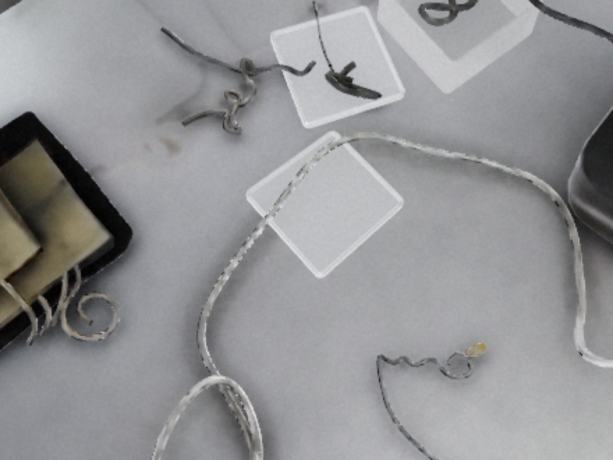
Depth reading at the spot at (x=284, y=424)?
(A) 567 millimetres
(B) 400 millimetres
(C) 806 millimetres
B
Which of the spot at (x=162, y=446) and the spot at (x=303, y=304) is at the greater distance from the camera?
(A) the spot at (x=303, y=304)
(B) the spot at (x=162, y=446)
A
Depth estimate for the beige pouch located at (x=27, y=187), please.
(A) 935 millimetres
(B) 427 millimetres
B
